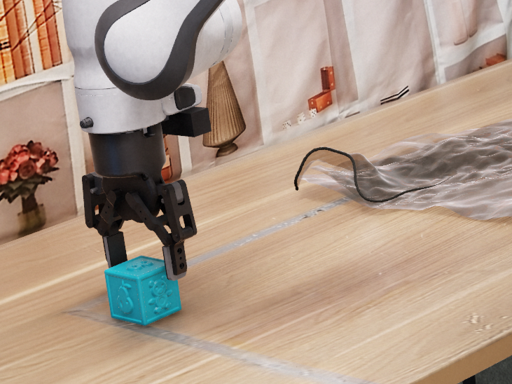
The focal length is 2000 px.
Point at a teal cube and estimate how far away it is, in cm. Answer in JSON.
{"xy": [140, 303], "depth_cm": 207.4}
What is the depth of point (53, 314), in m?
2.152
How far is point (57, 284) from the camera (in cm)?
224.8
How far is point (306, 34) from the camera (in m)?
2.738
